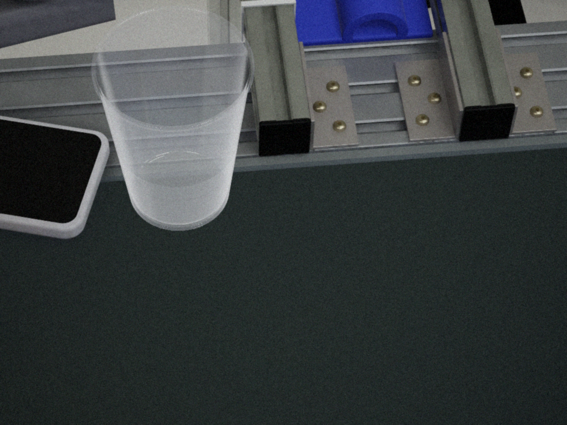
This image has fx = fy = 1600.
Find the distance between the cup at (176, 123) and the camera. Roughly 90 centimeters
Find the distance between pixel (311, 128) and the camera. Roughly 94 centimeters
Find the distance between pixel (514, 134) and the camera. Roughly 96 centimeters
